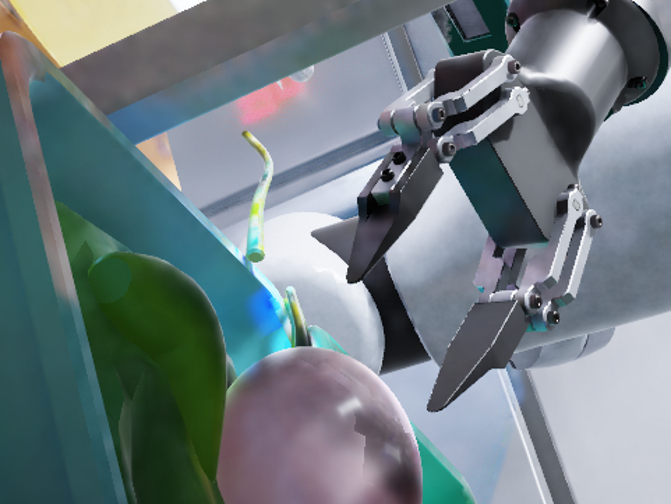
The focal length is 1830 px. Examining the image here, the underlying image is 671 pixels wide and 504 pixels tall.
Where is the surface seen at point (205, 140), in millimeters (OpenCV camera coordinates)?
(-174, -150, 2454)

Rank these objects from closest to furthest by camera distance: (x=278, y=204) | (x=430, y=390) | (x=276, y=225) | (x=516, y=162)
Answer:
(x=516, y=162) → (x=276, y=225) → (x=430, y=390) → (x=278, y=204)

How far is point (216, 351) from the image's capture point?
1.964 ft

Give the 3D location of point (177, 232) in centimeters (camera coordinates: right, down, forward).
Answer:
(-5.8, -0.7, 67.2)

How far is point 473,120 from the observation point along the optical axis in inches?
26.84

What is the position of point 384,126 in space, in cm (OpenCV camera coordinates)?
(1.8, -4.6, 67.5)

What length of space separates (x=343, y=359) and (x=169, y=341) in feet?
0.216

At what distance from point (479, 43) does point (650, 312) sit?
51.5cm

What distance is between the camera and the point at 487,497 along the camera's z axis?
2.091 m

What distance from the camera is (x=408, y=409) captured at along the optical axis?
2.174 metres

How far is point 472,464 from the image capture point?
83.28 inches

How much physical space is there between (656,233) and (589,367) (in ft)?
2.882

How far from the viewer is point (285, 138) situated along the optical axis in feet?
7.903

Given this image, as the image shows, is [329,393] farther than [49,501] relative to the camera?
Yes

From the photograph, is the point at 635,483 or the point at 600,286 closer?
the point at 600,286

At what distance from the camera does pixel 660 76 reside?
763 mm

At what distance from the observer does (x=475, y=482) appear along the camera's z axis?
210.4cm

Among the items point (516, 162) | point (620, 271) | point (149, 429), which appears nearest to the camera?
point (149, 429)

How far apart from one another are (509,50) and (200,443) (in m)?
0.236

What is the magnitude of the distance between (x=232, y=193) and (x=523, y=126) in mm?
1704

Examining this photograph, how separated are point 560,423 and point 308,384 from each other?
152.6 centimetres

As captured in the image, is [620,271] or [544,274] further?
[620,271]

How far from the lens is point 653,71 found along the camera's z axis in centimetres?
76.0
